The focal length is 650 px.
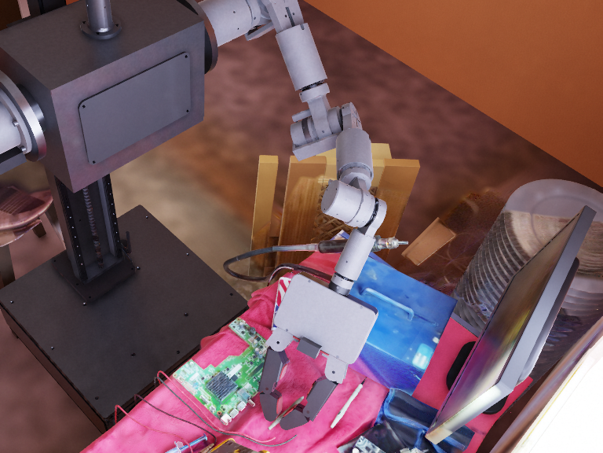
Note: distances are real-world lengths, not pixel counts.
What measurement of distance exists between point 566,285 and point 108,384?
1164mm

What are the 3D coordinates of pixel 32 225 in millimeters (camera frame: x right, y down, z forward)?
(-793, -3, 1922)

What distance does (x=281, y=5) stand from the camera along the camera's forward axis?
4.455ft

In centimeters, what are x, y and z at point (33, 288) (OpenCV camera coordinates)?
(-77.2, 17.7, 187.5)

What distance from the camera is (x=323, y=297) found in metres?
1.235

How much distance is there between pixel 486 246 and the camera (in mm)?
1682

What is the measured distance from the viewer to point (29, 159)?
3.749 feet

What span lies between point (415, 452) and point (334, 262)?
0.490 meters

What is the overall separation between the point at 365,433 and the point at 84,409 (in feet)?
2.862

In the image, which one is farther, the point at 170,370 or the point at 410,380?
the point at 170,370

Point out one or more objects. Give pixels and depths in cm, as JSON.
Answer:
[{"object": "green circuit board", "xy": [243, 382], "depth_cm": 134.9}, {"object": "black monitor", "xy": [477, 379], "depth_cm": 115.7}, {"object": "looping cable", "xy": [266, 279], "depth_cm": 165.3}]

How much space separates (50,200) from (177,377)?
0.890m

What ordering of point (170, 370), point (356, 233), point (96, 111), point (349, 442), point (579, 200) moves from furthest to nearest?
point (170, 370) → point (579, 200) → point (349, 442) → point (356, 233) → point (96, 111)

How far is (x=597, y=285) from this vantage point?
1.471m

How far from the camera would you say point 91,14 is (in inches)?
42.98

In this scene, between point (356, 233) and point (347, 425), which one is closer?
point (356, 233)

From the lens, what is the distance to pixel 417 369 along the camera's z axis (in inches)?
49.85

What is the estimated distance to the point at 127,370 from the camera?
1.751 metres
